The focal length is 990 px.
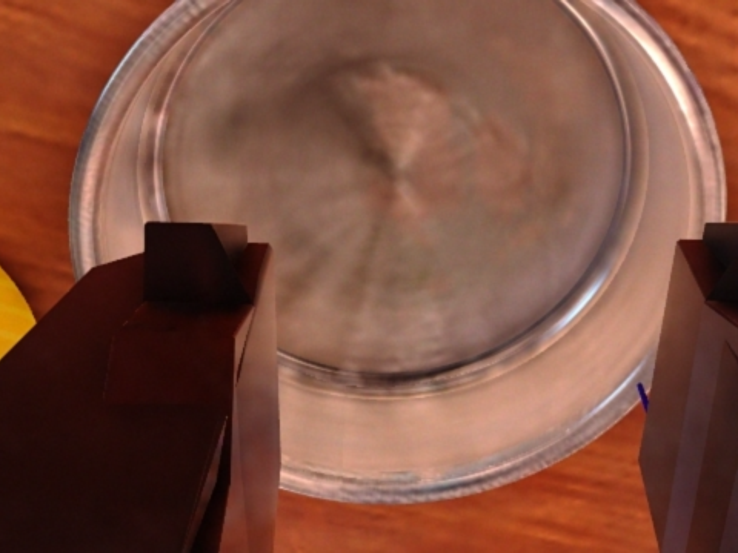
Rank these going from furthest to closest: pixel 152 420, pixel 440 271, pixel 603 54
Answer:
pixel 440 271
pixel 603 54
pixel 152 420

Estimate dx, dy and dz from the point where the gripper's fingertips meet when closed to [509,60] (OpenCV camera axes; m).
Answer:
(0.016, -0.043, 0.088)

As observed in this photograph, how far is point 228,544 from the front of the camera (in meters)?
0.047

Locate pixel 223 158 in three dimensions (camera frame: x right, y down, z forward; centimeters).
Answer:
(-2.5, -2.0, 17.0)

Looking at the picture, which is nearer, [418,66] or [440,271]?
[418,66]

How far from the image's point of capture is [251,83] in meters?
0.163

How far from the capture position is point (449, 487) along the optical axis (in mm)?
174

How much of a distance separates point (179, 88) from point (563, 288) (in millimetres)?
78

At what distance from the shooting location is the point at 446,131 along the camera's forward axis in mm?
168

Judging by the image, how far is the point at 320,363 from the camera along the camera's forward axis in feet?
0.631

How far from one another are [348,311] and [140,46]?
0.071m

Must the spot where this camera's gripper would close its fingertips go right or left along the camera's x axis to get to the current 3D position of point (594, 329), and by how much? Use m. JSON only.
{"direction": "right", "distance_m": 0.034}

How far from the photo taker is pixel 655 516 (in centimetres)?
7.2

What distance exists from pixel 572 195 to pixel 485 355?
3.7 cm

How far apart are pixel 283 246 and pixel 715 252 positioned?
0.121 m

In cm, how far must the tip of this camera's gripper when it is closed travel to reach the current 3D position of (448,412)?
11.5

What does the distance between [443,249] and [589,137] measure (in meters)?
0.033

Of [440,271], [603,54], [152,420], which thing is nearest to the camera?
[152,420]

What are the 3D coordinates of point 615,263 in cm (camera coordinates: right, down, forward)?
(4.5, -0.2, 17.9)

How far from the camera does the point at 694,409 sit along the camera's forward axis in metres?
0.061

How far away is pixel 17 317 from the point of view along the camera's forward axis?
181mm

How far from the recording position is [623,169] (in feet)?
0.563

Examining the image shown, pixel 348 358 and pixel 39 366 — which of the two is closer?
pixel 39 366

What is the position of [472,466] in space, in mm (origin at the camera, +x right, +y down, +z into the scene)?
(18, 34, 175)

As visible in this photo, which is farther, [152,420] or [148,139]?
[148,139]

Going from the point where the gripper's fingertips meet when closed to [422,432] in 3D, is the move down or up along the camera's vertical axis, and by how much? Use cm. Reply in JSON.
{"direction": "down", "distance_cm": 2.2}

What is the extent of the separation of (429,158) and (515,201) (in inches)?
0.69
